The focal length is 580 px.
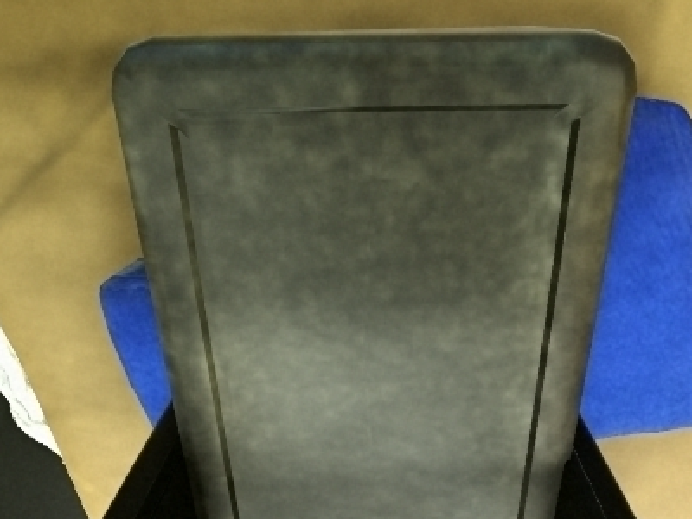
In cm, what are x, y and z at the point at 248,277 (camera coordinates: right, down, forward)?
(-1.0, 0.2, 6.3)

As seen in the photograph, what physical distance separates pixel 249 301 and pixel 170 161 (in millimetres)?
17

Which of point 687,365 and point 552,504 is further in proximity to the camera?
point 687,365

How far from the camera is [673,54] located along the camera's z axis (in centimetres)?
11.0

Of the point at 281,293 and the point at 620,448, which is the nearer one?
the point at 281,293

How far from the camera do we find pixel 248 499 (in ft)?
0.245

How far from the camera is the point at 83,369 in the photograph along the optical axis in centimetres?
13.6

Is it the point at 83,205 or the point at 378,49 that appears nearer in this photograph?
the point at 378,49

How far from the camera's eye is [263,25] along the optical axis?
0.372 ft

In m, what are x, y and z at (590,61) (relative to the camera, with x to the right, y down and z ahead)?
(0.022, -0.018, 0.054)

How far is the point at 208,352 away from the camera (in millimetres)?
66

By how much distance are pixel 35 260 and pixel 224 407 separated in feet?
0.261

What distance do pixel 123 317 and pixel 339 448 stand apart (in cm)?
5.9

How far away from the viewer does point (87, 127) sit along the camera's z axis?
120mm

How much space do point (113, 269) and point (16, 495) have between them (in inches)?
18.74

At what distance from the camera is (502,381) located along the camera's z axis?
6.7cm

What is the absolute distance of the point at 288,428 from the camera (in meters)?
0.070
